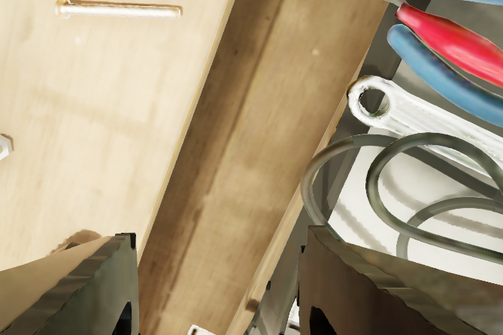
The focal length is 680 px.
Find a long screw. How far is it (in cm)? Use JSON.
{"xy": [165, 12], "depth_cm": 26.4}
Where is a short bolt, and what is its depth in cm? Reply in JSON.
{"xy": [0, 151], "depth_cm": 30.0}
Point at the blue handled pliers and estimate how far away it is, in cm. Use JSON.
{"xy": [446, 77], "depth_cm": 23.0}
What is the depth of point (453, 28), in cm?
22.0
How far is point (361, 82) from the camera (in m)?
0.243
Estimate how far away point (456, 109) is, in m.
0.250
